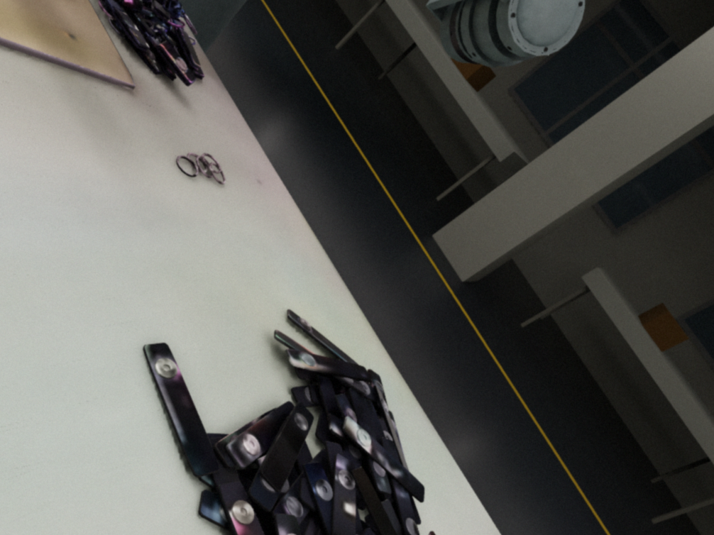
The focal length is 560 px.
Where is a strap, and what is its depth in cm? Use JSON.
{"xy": [196, 434], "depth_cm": 34.5}
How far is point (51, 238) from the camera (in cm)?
35.8
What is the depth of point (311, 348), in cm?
52.2
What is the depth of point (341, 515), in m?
0.364
